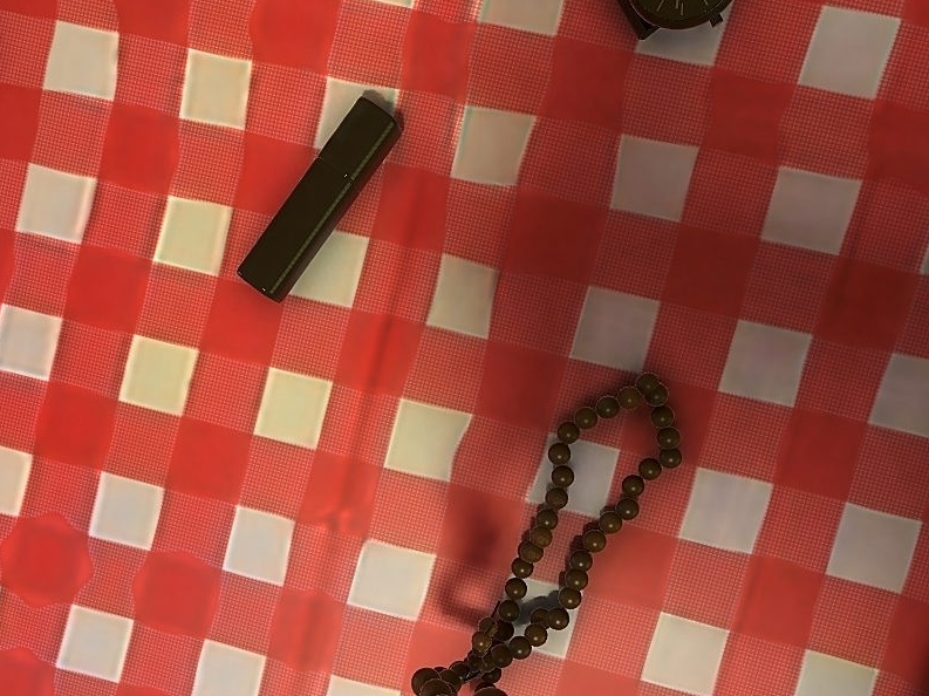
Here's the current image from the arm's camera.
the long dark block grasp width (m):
0.019
